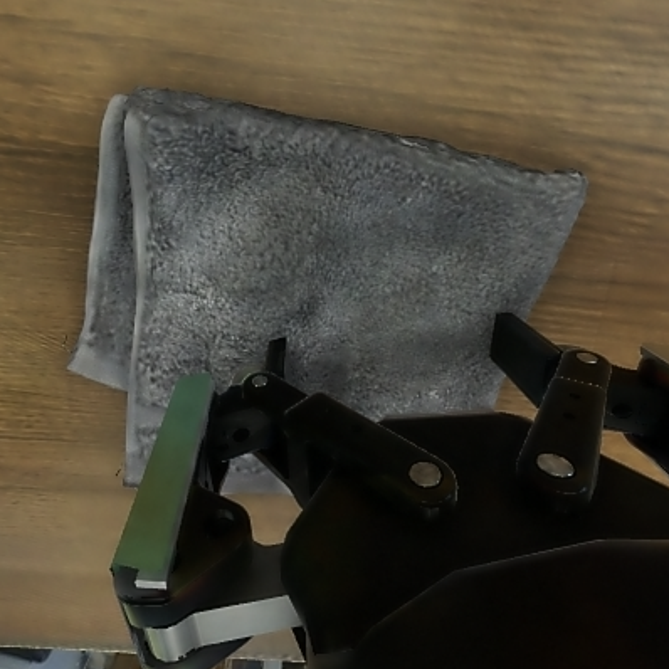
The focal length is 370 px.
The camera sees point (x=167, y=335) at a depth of one hundred forty-nine millimetres.
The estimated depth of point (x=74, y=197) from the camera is one hundred thirty-seven millimetres.
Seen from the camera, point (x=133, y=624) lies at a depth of sixty-six millimetres.
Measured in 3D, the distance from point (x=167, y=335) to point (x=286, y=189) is seventy-eight millimetres.
